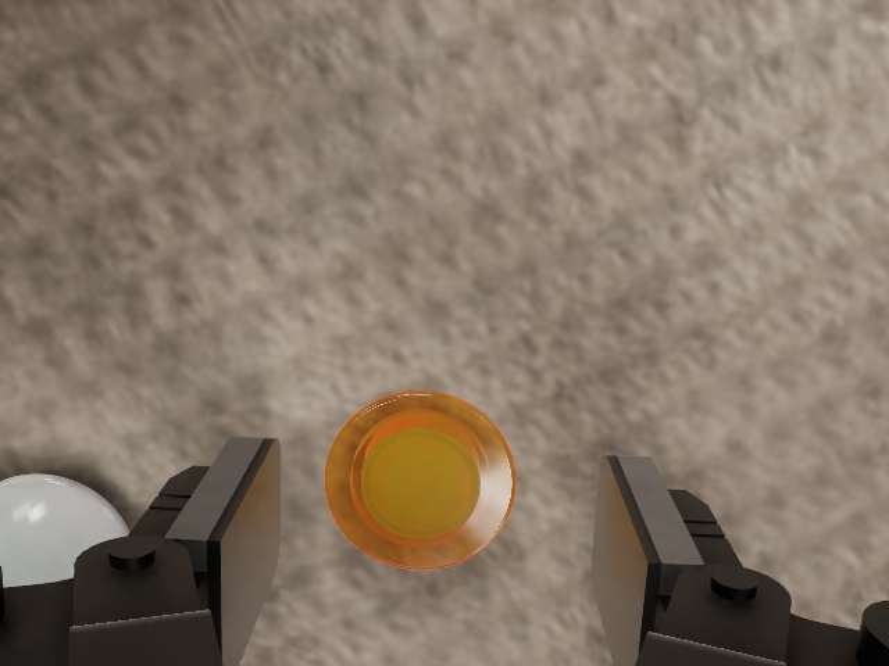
which direction should the robot hand go, and how much, to face the spot at (363, 656) straight on
Answer in a sentence.
=> The offset is 13mm left and 34mm down.
left/right + up/down from the gripper axis to the spot at (75, 203)
Answer in a sentence.
=> I'd say 56mm left and 44mm up.
Give me the fingertip distance to the spot at (342, 602). Tell me briefly.
=> 34mm, roughly.
Estimate depth: the spot at (75, 203). Tell me briefly.
=> Estimated at 159mm.
